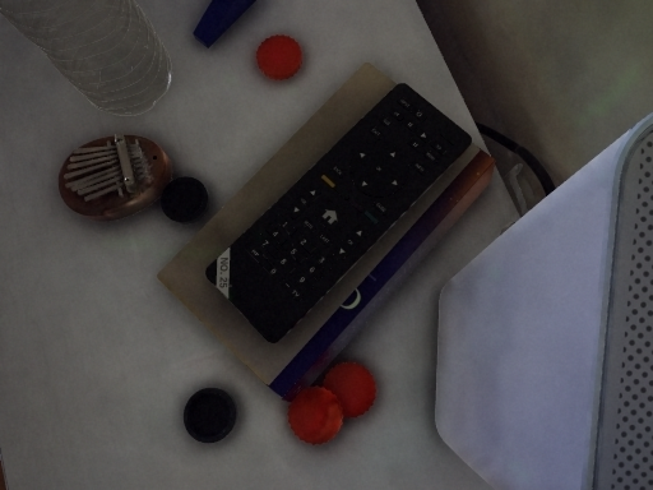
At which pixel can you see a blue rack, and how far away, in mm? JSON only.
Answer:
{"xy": [212, 23], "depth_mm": 346}

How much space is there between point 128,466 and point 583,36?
354 mm

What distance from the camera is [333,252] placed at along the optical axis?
10.32 inches

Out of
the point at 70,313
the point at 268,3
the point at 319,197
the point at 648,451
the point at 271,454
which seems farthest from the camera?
the point at 268,3

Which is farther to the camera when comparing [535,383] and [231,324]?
[231,324]

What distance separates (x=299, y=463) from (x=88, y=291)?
0.173m

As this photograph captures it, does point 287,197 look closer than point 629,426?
No

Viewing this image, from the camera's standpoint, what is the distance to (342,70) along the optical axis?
347mm

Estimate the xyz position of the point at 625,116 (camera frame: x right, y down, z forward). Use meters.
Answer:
(0.151, -0.065, 0.246)

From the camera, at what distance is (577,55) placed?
269 millimetres

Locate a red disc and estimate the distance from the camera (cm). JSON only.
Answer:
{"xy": [278, 60], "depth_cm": 34.3}

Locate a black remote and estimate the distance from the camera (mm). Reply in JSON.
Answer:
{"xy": [290, 241], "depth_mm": 265}

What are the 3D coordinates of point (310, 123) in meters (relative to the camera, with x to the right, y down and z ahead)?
(-0.010, -0.077, 0.307)

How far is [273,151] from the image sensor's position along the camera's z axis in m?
0.335

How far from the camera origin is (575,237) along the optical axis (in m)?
0.116

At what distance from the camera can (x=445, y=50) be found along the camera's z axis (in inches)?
17.56

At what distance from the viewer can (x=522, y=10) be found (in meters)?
0.307

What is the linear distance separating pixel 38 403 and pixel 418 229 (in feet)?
0.844

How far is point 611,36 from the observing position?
23.9 cm

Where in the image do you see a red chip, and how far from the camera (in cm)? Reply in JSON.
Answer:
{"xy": [322, 412], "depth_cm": 28.4}

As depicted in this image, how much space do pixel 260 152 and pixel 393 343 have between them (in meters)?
0.155
